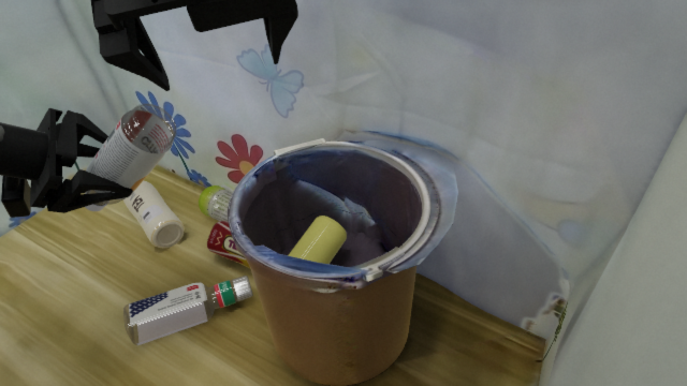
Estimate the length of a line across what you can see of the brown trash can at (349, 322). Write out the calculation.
Real size ≈ 21.1 cm
Edges: (264, 312), (408, 330)
Size in the image = √((408 - 264)² + (330 - 312)²) = 145 px
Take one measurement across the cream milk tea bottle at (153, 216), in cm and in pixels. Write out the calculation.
Real size ≈ 6.2 cm
Edges: (141, 226), (168, 206)
Size in the image = √((168 - 141)² + (226 - 206)²) = 34 px
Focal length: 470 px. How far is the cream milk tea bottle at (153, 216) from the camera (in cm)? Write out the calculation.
Depth = focal length × real size / size in the image = 470 × 6.2 / 34 = 85.7 cm
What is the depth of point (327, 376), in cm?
67.1
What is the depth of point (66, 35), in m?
0.96
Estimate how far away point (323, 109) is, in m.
0.72
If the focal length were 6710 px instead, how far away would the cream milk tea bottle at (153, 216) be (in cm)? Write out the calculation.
Depth = focal length × real size / size in the image = 6710 × 6.2 / 34 = 1223.6 cm
